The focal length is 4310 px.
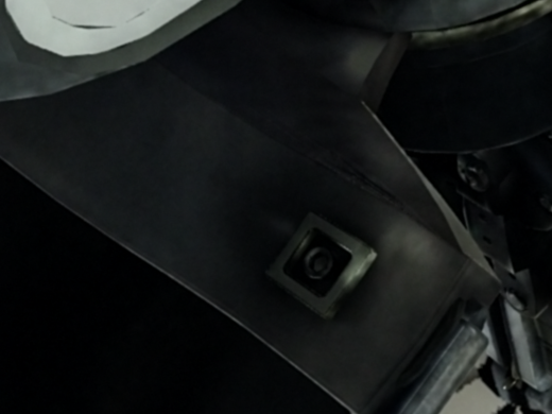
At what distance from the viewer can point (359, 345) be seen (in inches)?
31.33

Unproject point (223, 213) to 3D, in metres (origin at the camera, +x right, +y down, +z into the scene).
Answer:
(-0.010, 0.001, 0.816)

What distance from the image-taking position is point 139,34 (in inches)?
29.33

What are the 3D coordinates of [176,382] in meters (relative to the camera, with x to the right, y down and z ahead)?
(-0.024, 0.043, 1.044)

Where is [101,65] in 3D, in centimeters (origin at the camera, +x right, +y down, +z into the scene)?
(-3.0, -2.4, 74.3)

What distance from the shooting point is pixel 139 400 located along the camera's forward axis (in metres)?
1.04

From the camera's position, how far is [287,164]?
813 millimetres

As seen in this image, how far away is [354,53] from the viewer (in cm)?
83.1

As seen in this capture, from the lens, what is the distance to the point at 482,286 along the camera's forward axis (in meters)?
0.80

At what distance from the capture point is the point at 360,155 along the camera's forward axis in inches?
31.95

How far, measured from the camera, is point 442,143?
2.863 feet

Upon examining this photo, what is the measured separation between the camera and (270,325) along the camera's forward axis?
804mm
